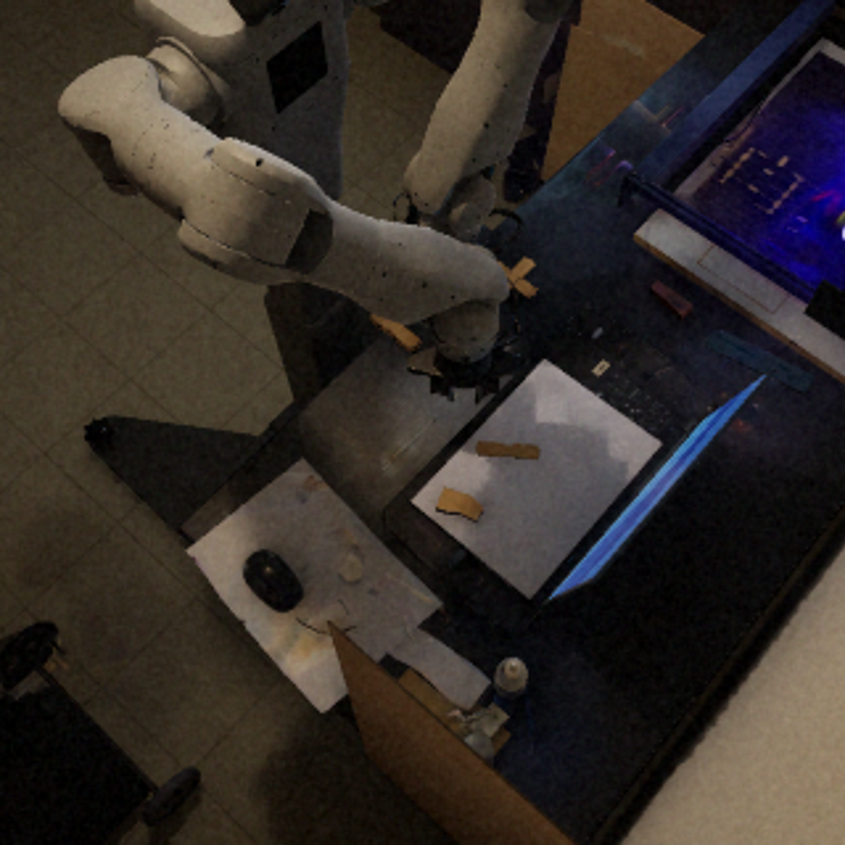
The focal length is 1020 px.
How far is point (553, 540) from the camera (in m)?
1.378
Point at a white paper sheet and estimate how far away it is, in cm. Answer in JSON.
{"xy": [566, 476], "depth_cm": 141.8}
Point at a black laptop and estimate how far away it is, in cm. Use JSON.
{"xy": [677, 421], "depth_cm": 145.9}
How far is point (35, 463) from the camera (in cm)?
229.1
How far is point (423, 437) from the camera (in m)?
1.486
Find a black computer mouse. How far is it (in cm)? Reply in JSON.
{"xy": [289, 587], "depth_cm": 135.7}
